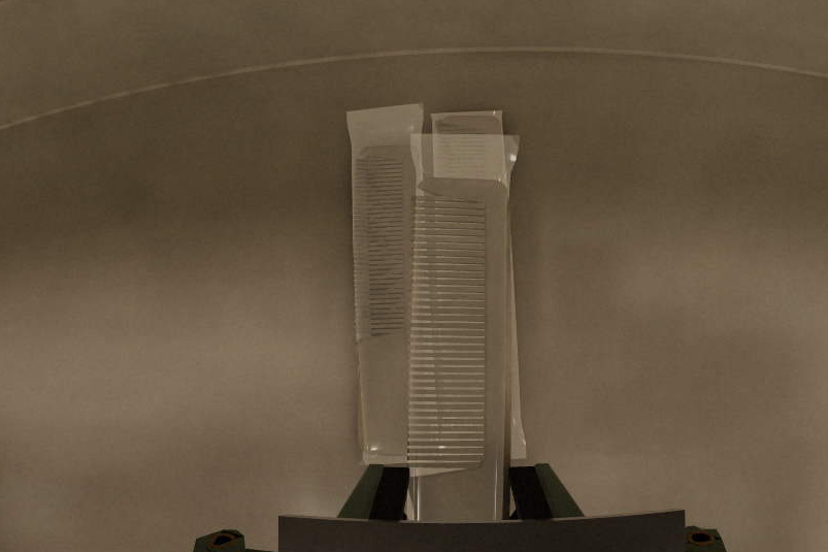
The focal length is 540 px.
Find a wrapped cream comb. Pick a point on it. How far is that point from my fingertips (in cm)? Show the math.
Where the fingertips would meet: pixel (459, 501), depth: about 15.0 cm
Wrapped cream comb: pixel (457, 455), depth: about 14.8 cm
Ahead = object depth - fingertip depth = 14.8 - 15.0 = -0.2 cm
Right of the fingertips: about -0.1 cm
Down from the fingertips: about -1.5 cm
Distance = sqrt(ahead^2 + right^2 + down^2) = sqrt((-0.2)^2 + (-0.1)^2 + (-1.5)^2) = 1.5 cm
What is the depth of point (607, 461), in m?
0.22
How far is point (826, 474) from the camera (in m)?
0.22
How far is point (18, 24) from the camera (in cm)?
17.2
